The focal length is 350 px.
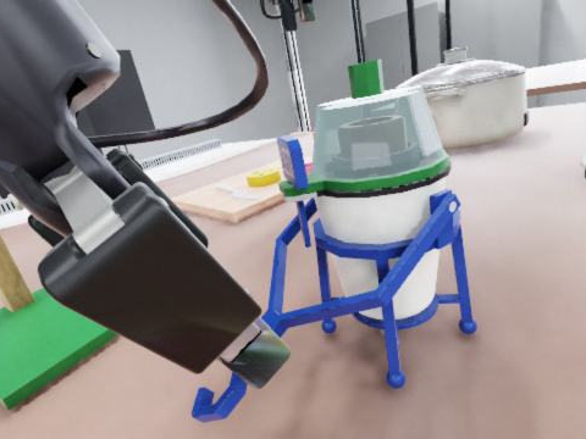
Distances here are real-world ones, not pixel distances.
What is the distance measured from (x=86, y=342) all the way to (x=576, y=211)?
476 mm

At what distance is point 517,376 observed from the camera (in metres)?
0.188

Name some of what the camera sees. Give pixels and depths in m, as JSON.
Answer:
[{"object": "stand", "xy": [38, 332], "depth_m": 0.312}, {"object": "dome", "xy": [383, 144], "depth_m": 0.163}, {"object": "blue hanger", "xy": [431, 233], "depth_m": 0.159}, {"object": "cooking pot", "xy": [442, 77], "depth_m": 0.644}]

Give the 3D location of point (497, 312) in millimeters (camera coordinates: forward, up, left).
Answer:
(237, -65, -141)

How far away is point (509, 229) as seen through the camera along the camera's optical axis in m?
0.343

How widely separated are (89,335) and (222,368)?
12.9cm

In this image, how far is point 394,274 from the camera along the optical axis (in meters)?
0.153

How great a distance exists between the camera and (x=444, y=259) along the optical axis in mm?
316

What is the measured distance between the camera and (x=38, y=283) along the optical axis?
45.7 centimetres

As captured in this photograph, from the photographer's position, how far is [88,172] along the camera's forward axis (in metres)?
0.087

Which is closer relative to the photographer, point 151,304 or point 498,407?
point 151,304

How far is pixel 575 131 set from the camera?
654mm

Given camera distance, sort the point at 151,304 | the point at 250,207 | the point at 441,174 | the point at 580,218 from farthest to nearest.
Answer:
1. the point at 250,207
2. the point at 580,218
3. the point at 441,174
4. the point at 151,304

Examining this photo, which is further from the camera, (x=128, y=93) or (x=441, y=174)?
(x=128, y=93)

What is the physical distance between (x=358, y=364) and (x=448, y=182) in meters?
0.384

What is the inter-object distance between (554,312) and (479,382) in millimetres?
85

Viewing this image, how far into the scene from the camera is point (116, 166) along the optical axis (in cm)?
11.1

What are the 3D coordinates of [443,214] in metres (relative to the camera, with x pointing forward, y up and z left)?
(0.161, 0.003, -0.070)
